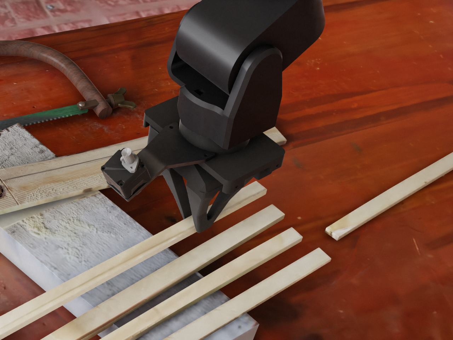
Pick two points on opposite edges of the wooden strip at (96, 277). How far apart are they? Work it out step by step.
Real size ≈ 1.5 cm
Opposite edges: (91, 268), (100, 284)
Size in the image = sqrt((100 - 91)^2 + (284 - 268)^2) = 18 px
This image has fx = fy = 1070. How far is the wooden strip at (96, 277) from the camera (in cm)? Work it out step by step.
Distance from the camera = focal length * real size / size in the image = 1070 * 1.5 / 18 = 89.2 cm
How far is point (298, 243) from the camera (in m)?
0.994
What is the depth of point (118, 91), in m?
1.071
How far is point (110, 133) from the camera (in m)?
1.045
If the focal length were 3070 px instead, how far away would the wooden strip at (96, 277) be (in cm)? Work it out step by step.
Distance from the camera = focal length * real size / size in the image = 3070 * 1.5 / 18 = 255.8 cm
